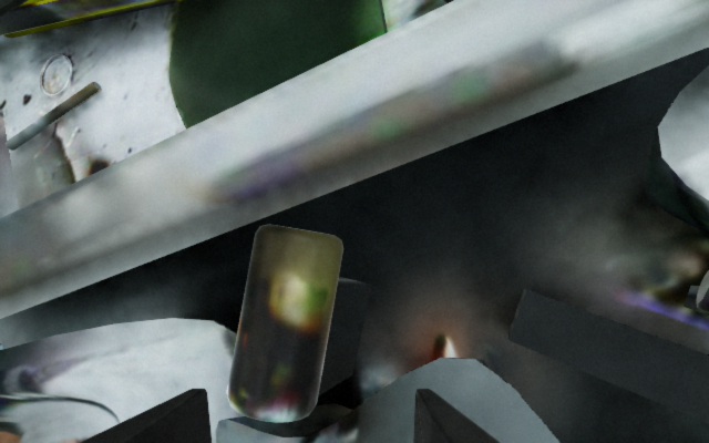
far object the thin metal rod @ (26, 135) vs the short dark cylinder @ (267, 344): The thin metal rod
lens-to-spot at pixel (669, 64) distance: 15 cm
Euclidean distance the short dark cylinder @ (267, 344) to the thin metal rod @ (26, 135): 22 cm
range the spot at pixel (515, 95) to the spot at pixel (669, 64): 14 cm
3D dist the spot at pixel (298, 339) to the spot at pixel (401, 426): 3 cm
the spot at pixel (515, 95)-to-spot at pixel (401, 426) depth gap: 5 cm
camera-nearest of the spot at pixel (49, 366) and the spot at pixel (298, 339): The spot at pixel (298, 339)
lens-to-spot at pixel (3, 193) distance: 23 cm
